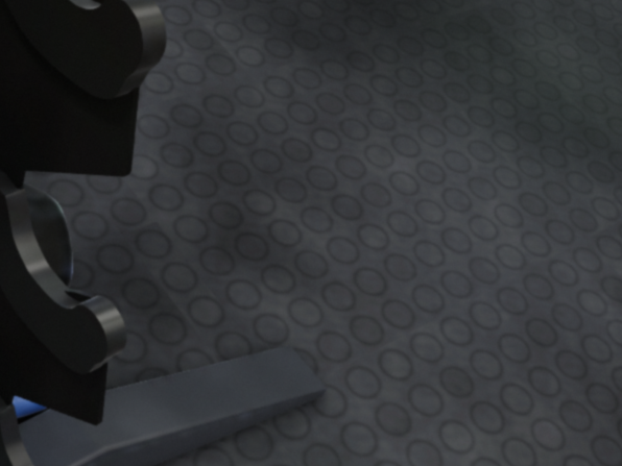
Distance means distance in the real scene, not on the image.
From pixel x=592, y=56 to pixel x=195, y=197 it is 52 cm.
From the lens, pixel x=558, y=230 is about 97 cm away.
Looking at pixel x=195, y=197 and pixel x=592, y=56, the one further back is pixel x=592, y=56.
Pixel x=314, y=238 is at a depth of 87 cm.
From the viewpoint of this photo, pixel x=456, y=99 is 105 cm away.
